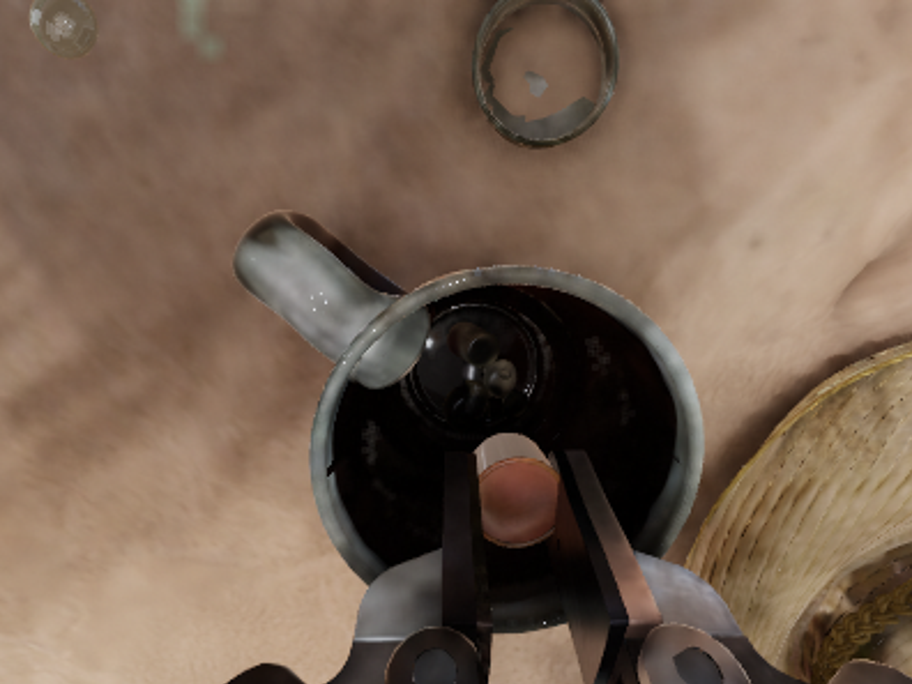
For the fingers to line up with the thin round ring at pixel 567,123, the hand should shift 1.1 in to the right.
For the fingers to line up with the glass gem at pixel 47,19, the hand should shift 5.4 in to the left.
The gripper's remaining advance to be level with the thin round ring at pixel 567,123 is 3.8 in.
The forward distance from the fingertips along the gripper's pointing direction to the glass gem at pixel 47,19 is 3.7 in.
